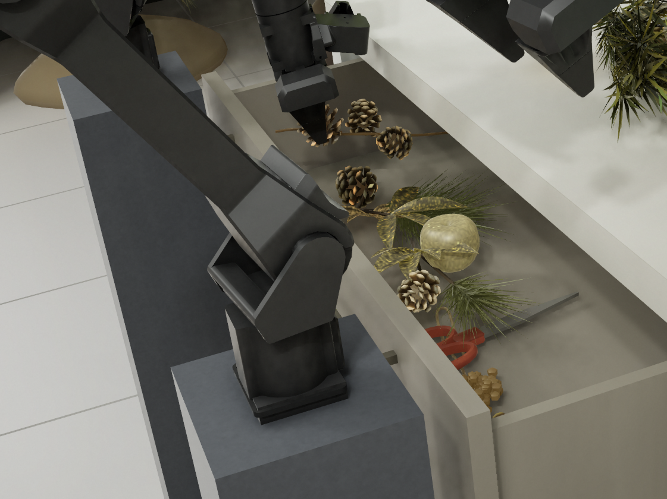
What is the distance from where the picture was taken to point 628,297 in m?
1.280

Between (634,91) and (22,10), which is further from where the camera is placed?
(634,91)

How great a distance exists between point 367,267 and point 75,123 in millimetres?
438

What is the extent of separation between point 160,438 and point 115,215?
30.2 cm

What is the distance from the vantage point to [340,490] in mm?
853

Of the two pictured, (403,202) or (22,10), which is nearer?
(22,10)

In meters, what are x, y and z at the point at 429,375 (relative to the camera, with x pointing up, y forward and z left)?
(-0.092, 0.961, -0.071)

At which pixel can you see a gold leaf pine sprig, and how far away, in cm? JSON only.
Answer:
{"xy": [397, 210], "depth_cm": 140.9}

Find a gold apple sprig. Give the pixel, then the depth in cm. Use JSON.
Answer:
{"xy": [449, 250], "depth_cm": 128.2}

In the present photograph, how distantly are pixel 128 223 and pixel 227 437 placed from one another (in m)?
0.636

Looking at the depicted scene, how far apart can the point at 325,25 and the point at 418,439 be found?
2.146ft

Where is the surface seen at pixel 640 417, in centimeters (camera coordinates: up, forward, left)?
(-12.4, 96.9, -22.7)

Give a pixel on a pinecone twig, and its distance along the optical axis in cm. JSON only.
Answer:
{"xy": [398, 145], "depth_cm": 142.4}

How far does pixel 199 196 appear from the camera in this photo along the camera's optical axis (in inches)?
57.65

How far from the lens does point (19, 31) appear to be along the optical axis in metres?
0.682

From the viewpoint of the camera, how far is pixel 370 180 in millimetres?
1508

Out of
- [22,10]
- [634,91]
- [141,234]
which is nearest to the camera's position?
[22,10]

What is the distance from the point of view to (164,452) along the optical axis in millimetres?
1596

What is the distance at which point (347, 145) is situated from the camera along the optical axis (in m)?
1.640

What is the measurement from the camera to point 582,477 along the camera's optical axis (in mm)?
976
